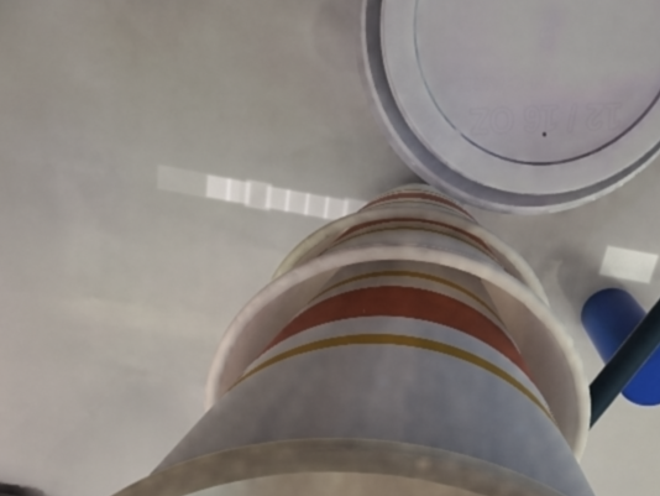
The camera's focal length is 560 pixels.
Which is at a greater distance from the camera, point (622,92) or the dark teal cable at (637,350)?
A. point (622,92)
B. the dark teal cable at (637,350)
B. the dark teal cable at (637,350)
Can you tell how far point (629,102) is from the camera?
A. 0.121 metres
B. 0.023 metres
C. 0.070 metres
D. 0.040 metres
A. 0.121 metres
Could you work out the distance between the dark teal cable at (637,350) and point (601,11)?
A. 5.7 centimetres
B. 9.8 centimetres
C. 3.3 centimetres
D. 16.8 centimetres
B. 9.8 centimetres
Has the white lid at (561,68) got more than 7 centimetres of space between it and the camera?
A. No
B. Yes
B. Yes
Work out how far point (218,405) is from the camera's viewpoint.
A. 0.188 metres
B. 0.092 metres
B. 0.092 metres
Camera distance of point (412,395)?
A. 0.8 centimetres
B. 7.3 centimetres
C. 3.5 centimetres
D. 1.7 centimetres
B. 7.3 centimetres
